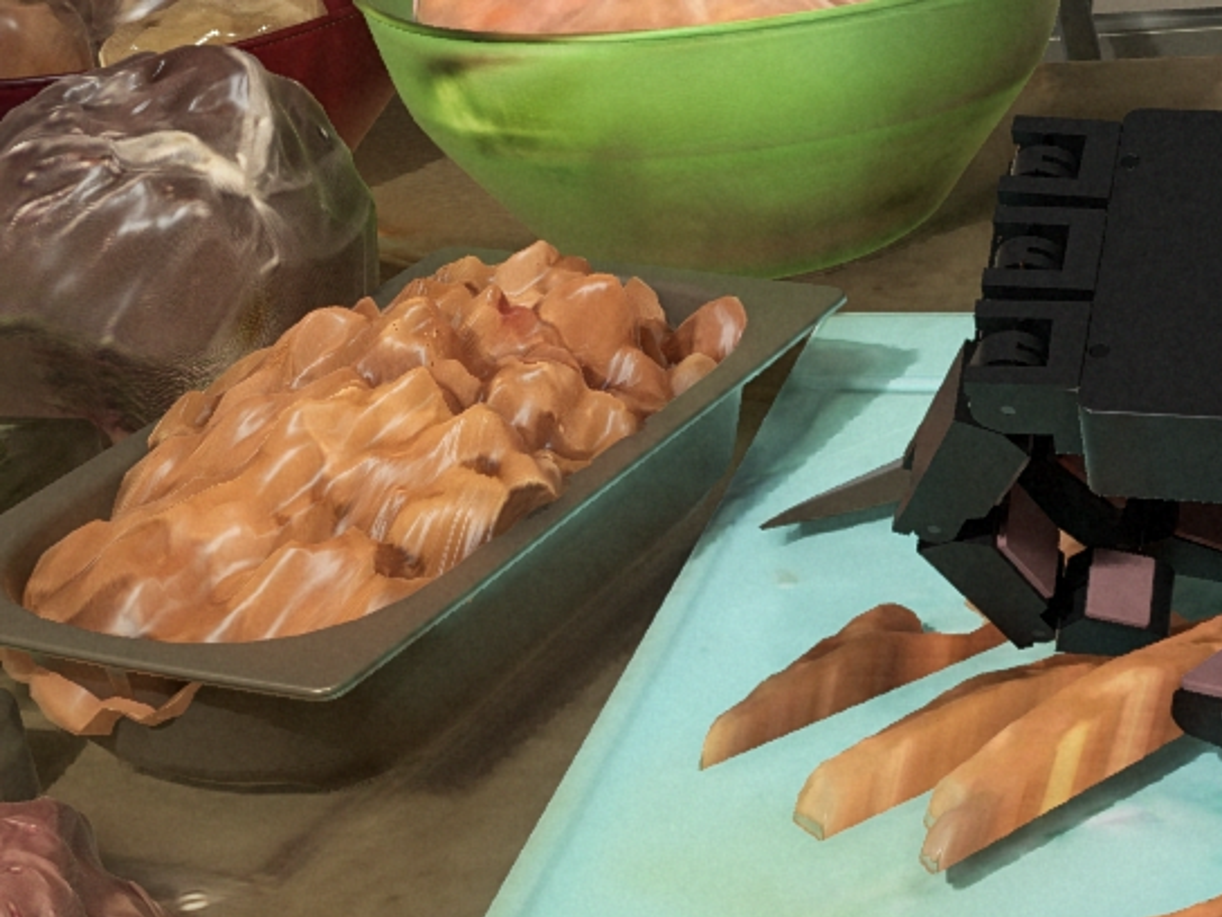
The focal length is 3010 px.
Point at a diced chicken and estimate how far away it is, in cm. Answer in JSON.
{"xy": [180, 459], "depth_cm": 98.3}
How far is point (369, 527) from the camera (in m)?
0.94
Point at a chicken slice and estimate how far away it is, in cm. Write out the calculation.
Pixel: (1047, 774)
Edges: (1094, 670), (1143, 756)
Size in the image = √((1143 − 1094)² + (756 − 670)²) = 99 px
True size ≈ 2.9 cm
Distance from the camera = focal length × true size / size in the image = 3010 × 2.9 / 99 = 88.2 cm
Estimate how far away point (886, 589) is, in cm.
99.7
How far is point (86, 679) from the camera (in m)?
0.91
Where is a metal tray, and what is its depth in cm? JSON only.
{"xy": [598, 531], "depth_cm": 99.9}
